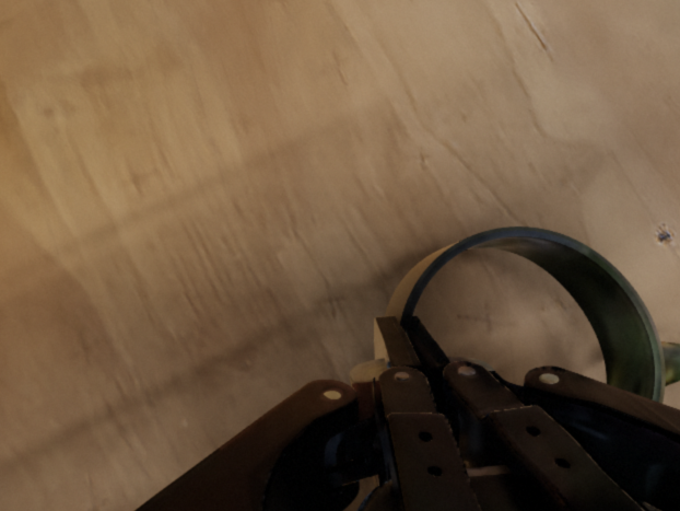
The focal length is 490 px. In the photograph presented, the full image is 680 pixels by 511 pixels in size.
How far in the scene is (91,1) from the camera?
219 mm

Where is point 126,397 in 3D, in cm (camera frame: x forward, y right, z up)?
(20.1, -8.7, -5.7)

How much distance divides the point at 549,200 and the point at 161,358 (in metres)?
0.178

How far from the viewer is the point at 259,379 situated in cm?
20.3

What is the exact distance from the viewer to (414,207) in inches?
8.36

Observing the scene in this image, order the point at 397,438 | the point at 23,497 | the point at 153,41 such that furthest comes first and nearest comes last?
the point at 153,41, the point at 23,497, the point at 397,438

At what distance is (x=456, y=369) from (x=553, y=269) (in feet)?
0.253

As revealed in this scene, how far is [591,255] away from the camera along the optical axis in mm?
160

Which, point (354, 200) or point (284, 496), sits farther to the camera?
point (354, 200)

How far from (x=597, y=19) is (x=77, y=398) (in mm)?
283

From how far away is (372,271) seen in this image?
0.686 ft

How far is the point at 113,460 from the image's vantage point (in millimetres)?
199

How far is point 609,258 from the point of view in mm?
212

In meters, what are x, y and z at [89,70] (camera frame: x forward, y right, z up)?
(0.216, -0.115, 0.085)

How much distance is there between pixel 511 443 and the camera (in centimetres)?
9.3

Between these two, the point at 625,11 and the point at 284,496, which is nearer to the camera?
the point at 284,496

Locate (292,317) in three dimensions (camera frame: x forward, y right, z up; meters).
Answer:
(0.206, -0.020, -0.025)

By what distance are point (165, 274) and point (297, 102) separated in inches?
3.74

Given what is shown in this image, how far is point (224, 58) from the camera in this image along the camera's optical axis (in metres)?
0.218

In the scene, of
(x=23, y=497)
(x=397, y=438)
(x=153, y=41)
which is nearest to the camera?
(x=397, y=438)

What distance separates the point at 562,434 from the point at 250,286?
0.458 ft

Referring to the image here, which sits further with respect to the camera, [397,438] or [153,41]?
[153,41]

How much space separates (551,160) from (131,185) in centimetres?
18.5
